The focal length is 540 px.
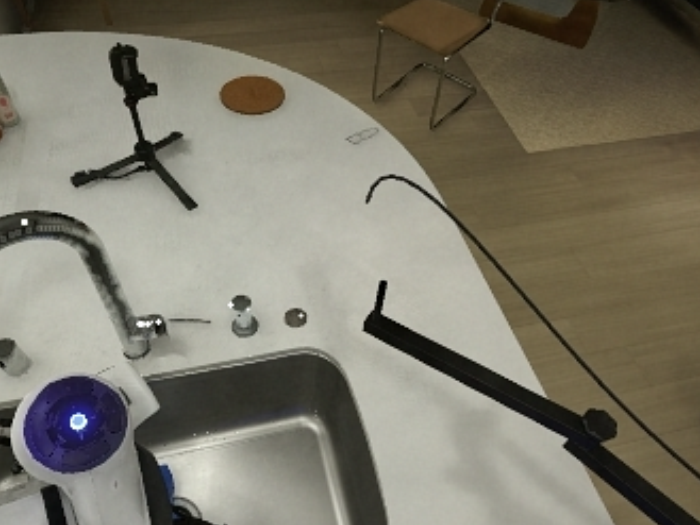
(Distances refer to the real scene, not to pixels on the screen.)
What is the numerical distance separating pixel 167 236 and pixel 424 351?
2.590ft

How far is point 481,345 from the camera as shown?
105.6cm

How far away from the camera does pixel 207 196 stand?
1.269 meters

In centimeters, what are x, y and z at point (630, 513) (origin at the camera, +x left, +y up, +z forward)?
(-92.8, -83.4, 177.7)

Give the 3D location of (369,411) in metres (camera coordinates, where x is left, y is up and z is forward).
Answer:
(-0.033, -0.266, 0.945)

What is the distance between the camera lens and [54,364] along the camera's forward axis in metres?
0.955

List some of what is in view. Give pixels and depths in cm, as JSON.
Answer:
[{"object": "black tripod", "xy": [122, 66], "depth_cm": 109.5}, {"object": "round trivet", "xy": [258, 100], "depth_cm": 151.2}]

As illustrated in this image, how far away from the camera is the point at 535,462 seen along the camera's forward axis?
909 mm

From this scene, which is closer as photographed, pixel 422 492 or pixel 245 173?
pixel 422 492

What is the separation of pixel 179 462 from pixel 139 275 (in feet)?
1.315

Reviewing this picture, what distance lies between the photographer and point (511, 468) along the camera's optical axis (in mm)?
899

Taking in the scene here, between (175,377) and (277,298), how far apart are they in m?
0.252

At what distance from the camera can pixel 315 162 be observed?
54.20 inches

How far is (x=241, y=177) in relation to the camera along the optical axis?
51.99 inches

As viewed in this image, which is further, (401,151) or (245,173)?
(401,151)

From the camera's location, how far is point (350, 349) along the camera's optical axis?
1.026m

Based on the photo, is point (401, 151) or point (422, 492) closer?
point (422, 492)

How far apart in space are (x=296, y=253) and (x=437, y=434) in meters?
0.483
